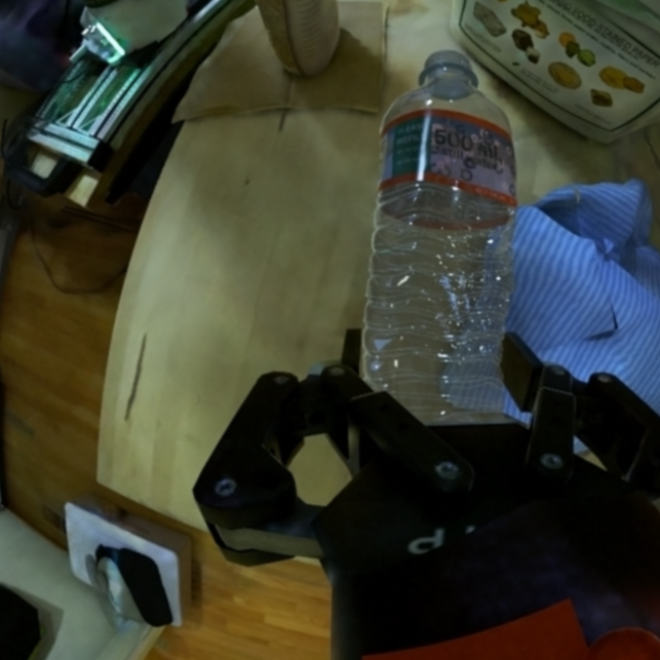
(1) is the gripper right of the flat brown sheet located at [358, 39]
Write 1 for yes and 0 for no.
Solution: 1
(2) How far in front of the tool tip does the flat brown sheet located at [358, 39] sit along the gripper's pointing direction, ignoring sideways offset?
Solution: approx. 0.229 m
